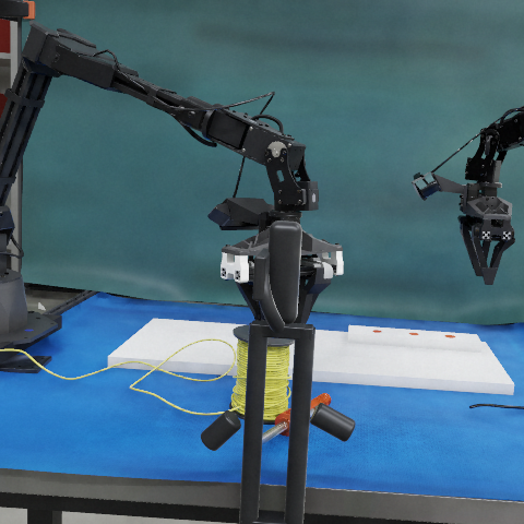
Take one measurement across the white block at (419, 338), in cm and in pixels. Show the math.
Real size ~ 21.7 cm
Edges: (348, 333), (482, 343)
Size in the image = sqrt((482 - 348)**2 + (343 - 333)**2) = 134 px
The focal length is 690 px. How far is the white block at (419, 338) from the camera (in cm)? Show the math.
Distance from the camera = focal length * real size / size in the image = 690 * 21.7 / 134 = 111.7 cm
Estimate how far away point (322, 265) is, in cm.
83.2
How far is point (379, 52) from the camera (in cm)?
130.3
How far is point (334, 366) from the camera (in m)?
0.985
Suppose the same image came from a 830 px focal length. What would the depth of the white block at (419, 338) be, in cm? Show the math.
Distance from the camera = focal length * real size / size in the image = 830 * 21.7 / 134 = 134.4 cm
